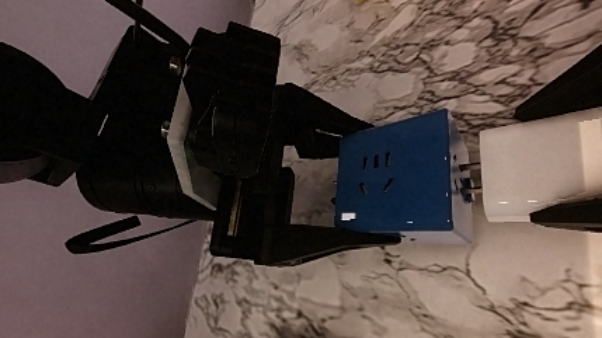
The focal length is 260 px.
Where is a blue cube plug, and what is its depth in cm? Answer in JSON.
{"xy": [393, 185], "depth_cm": 12.8}
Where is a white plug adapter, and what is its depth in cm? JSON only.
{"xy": [507, 161], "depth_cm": 11.2}
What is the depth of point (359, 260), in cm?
19.5
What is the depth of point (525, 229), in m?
0.138
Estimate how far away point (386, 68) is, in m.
0.223
